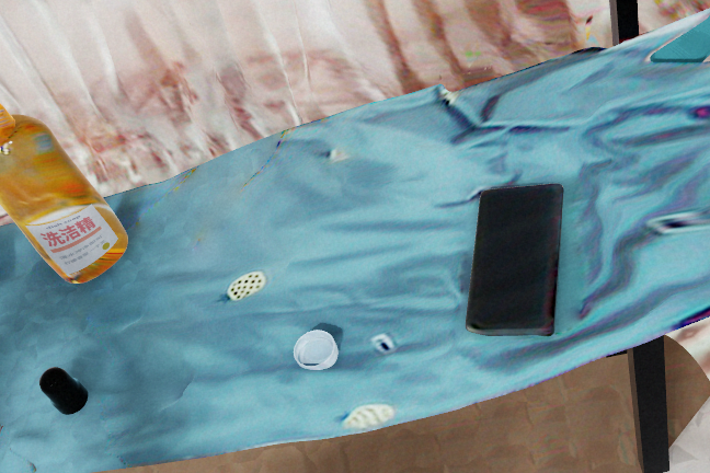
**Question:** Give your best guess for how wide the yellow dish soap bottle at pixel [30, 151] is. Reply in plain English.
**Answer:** Probably around 8.2 centimetres.

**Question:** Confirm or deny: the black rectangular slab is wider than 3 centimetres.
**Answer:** yes

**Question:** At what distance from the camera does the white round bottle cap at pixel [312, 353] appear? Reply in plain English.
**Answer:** The white round bottle cap at pixel [312, 353] sits about 86.1 centimetres away.

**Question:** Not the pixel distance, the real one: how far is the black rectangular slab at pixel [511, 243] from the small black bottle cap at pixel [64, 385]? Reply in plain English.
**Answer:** Looks like 43.9 centimetres.

